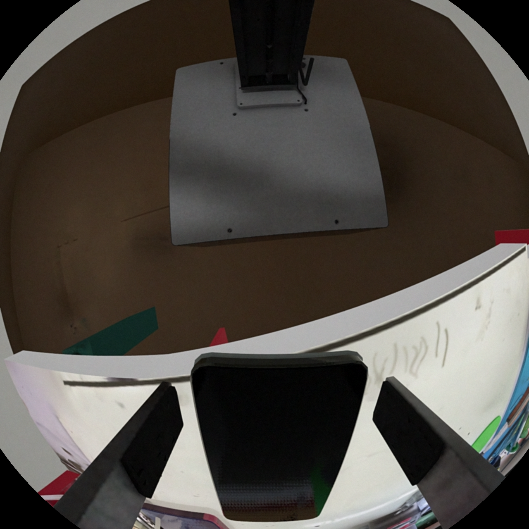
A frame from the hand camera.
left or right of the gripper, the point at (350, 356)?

right

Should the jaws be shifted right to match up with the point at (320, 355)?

yep

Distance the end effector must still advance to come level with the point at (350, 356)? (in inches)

0.2

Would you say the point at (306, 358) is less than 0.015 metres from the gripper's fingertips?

nope

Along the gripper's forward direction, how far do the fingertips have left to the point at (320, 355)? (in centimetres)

0.9

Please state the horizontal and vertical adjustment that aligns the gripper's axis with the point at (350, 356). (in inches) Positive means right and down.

1.1, -0.9

